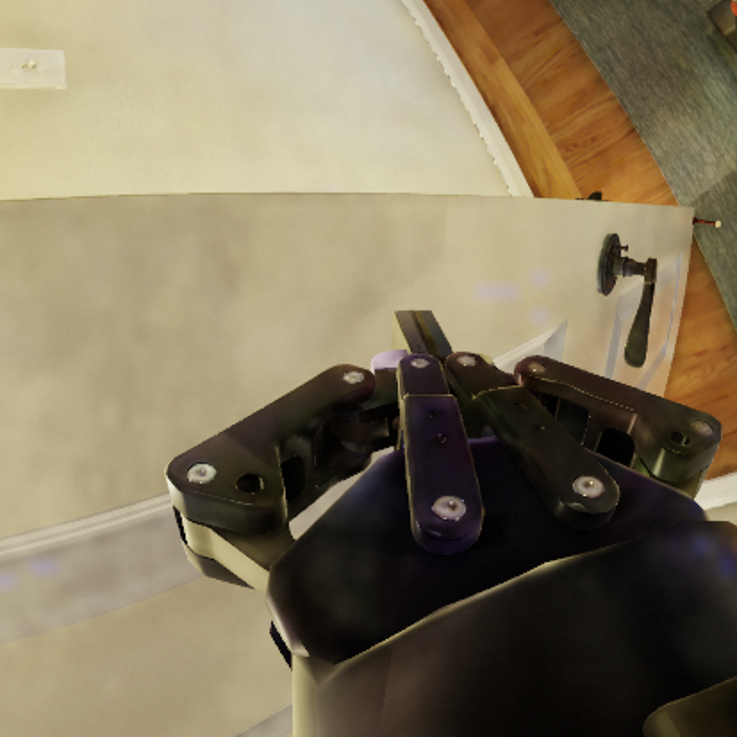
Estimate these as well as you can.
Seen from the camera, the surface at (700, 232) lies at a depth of 104.8 centimetres.
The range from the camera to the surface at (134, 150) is 58.5 centimetres.
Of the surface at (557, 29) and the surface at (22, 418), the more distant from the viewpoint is the surface at (557, 29).
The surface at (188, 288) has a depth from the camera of 14.2 centimetres.
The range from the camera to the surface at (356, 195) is 18.0 centimetres.
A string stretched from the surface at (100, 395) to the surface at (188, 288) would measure 4.3 centimetres.
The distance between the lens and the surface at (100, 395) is 13.2 centimetres.
